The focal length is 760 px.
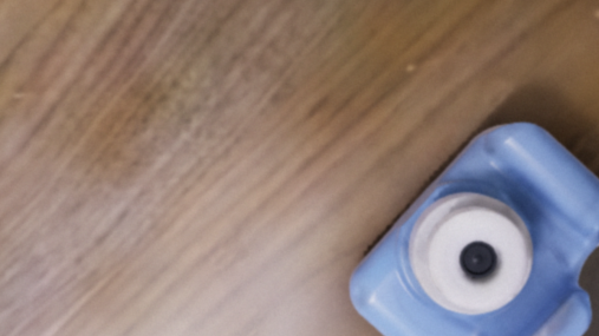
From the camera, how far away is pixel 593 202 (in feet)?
0.739

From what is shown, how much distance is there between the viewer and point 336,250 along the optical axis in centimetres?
26.0

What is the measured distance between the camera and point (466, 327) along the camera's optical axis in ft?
0.773

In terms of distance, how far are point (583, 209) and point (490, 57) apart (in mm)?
62

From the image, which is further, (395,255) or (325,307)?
(325,307)

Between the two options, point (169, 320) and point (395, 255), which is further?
point (169, 320)

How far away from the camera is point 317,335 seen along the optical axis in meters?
0.262

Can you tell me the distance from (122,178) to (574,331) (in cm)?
15.4

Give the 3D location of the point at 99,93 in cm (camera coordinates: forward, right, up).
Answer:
(26.3, -6.8, 2.5)

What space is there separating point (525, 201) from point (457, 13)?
0.224 ft

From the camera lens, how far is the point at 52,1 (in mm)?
263

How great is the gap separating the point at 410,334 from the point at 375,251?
0.092 feet

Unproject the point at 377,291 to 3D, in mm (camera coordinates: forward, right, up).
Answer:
(237, 24, -39)

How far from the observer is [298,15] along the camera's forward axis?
259 mm

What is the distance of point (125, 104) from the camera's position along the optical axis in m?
0.263

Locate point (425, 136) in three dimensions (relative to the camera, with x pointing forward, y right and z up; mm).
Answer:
(258, 43, 11)

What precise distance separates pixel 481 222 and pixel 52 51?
154mm

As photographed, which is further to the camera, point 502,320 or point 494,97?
point 494,97

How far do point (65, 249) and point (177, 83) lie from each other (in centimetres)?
6.9

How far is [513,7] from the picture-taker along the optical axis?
0.838 feet

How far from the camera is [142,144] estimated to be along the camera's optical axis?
0.863ft
